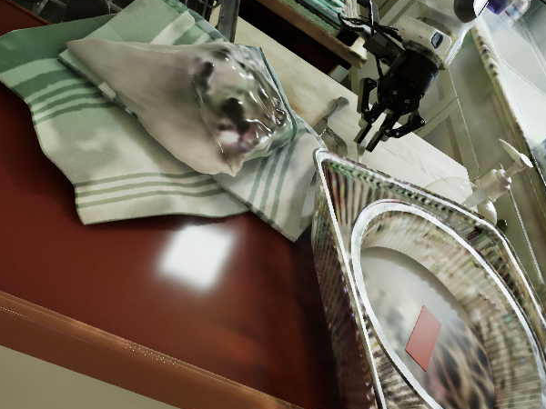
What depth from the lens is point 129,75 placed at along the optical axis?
0.457 m

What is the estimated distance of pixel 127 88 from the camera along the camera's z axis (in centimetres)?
45.8

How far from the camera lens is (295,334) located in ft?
1.429

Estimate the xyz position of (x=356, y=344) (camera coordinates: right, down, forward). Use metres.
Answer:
(0.056, 0.094, 0.397)

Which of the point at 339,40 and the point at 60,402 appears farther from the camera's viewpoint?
the point at 339,40

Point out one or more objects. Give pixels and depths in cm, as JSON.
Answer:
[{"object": "crumpled plastic packet", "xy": [207, 96], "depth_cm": 46.0}]

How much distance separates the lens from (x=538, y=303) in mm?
557

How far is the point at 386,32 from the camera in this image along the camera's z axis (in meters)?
1.044

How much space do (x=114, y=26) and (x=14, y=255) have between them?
250 millimetres

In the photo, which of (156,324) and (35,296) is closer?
(35,296)

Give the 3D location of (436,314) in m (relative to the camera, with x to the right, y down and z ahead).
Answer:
(0.148, 0.100, 0.530)

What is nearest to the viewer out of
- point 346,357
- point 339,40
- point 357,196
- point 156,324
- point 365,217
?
point 156,324

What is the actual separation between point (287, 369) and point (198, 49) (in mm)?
258

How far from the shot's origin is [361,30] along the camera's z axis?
1.016 m

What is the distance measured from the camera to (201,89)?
17.92 inches

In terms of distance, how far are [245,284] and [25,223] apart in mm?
158

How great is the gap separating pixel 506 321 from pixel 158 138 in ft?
1.167

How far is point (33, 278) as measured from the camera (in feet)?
1.113
